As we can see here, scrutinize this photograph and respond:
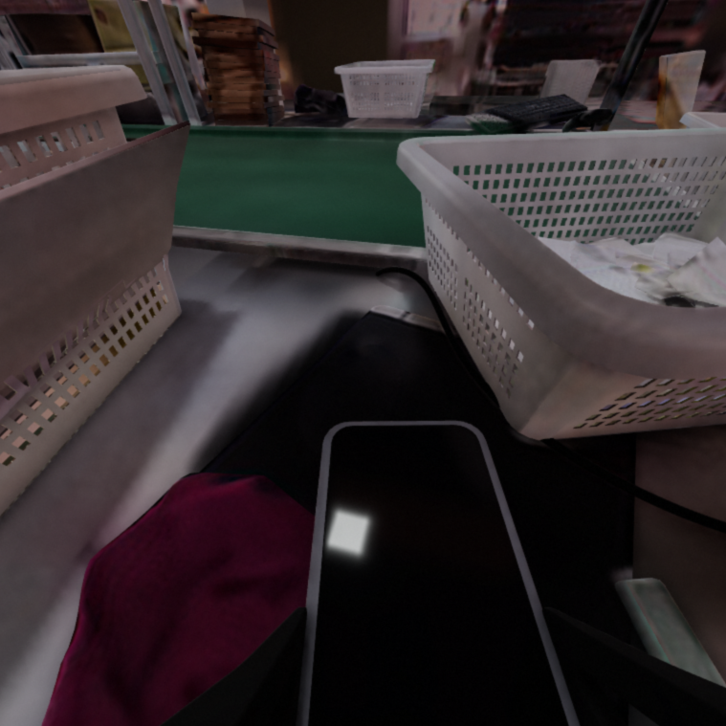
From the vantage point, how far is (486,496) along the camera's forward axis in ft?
0.353

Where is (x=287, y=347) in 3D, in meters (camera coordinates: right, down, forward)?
(-0.068, -0.006, 0.257)

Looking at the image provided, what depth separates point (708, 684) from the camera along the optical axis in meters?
0.044

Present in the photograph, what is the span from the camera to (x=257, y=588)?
108 millimetres

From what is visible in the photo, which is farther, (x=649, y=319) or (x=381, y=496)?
(x=381, y=496)

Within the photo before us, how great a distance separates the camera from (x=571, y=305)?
0.307 ft

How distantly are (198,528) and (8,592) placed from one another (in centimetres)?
9.6

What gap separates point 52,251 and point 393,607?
0.743 ft

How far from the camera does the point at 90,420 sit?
0.652 feet

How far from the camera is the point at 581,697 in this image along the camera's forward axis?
0.060 metres

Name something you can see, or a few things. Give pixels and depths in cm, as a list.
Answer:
- white scrap basket [605, 336]: 8.6 cm

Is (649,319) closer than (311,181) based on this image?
Yes

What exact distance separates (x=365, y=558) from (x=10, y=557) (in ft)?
0.638

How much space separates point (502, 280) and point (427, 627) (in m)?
0.131

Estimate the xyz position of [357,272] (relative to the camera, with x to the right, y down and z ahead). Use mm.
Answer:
(-8, -96, 360)

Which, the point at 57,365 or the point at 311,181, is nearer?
the point at 57,365

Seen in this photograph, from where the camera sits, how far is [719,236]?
1.159 feet

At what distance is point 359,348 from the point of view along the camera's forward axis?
0.251m
